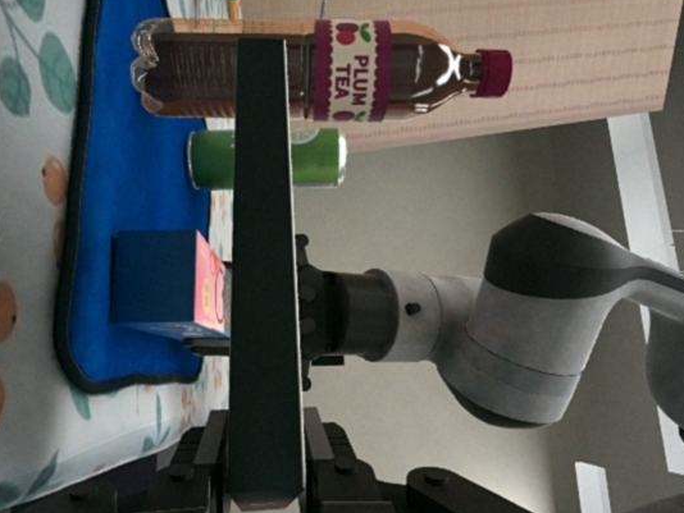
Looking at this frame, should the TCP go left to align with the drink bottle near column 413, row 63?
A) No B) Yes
A)
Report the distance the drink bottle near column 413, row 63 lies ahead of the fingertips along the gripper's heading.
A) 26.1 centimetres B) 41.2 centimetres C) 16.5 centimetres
C)
